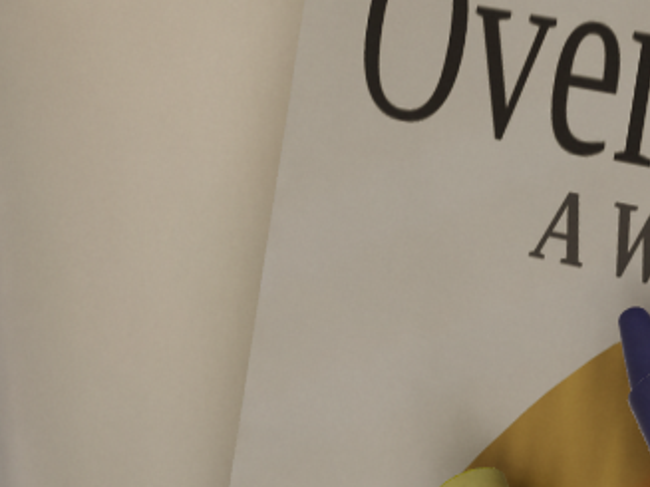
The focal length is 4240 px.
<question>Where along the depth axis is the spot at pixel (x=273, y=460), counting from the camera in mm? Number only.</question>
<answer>465</answer>
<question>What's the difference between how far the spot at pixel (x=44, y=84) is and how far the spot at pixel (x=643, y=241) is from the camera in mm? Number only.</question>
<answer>100</answer>
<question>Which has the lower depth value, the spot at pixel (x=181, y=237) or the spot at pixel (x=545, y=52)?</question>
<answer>spot at pixel (x=545, y=52)</answer>
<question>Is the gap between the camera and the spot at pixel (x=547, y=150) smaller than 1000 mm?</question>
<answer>Yes</answer>
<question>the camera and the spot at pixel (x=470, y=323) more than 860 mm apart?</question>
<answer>No</answer>
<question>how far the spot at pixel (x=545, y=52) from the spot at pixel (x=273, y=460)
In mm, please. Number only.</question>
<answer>59</answer>
